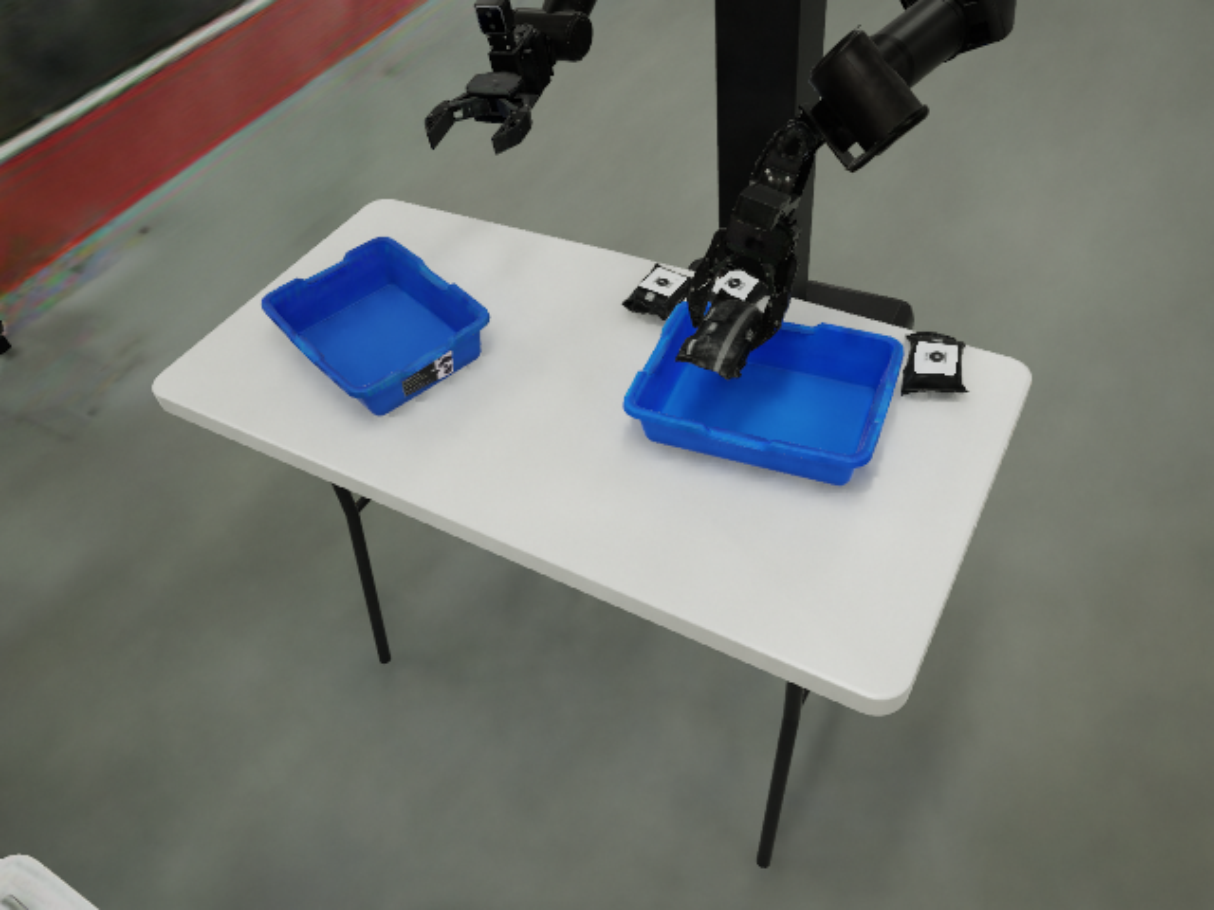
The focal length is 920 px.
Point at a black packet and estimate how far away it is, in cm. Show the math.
Position in the image: (717, 340)
Edge pixels: (700, 325), (751, 350)
Apparent size = √((751 − 700)² + (350 − 325)²) = 57 px
Actual size ≈ 7.2 cm
Distance = focal length × actual size ÷ apparent size = 920 × 7.2 ÷ 57 = 116.2 cm
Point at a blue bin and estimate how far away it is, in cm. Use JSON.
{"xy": [357, 325], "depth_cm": 148.7}
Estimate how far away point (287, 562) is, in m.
2.161
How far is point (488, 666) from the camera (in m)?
1.918
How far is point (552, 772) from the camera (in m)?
1.748
